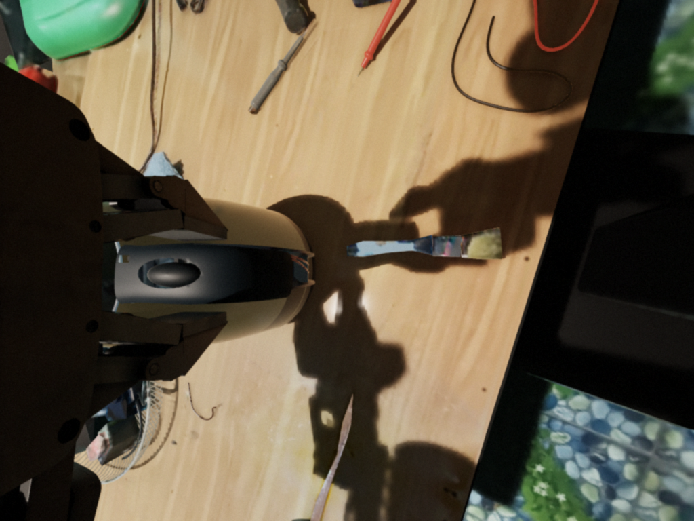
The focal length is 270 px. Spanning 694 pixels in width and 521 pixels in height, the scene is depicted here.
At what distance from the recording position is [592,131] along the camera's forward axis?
597 mm

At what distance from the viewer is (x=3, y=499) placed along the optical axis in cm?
12.9

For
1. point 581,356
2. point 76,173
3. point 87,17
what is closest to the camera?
point 76,173

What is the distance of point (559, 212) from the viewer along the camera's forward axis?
0.61 m

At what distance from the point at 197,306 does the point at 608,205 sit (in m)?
0.77

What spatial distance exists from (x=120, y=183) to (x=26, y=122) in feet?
0.14

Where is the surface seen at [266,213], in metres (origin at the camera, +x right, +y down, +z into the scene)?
(-0.086, -0.050, 0.295)

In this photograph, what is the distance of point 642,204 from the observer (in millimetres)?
559

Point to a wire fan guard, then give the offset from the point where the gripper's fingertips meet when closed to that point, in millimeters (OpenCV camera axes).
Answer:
(146, 426), offset (-207, 229, 239)

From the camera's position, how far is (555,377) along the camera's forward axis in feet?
2.00

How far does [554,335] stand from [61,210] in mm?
776

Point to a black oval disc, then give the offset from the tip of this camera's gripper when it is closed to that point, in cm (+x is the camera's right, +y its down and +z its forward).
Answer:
[187,275], offset (-0.3, -0.1, -1.2)

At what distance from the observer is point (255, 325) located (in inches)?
10.41

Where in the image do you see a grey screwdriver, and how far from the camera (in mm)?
(284, 62), 353 mm

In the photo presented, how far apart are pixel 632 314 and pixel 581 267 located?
12.7cm

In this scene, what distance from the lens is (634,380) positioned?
0.56 m

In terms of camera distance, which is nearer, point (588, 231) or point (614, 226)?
point (614, 226)

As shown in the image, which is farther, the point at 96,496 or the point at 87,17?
the point at 87,17

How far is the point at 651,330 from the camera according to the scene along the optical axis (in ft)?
1.80

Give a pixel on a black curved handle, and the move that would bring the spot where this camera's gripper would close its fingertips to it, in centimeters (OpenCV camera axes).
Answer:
(261, 275), offset (3.0, 0.0, 0.5)

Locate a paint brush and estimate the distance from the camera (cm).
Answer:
(488, 246), 26.2 cm

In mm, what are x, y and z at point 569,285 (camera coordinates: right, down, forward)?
(486, 54, 600)
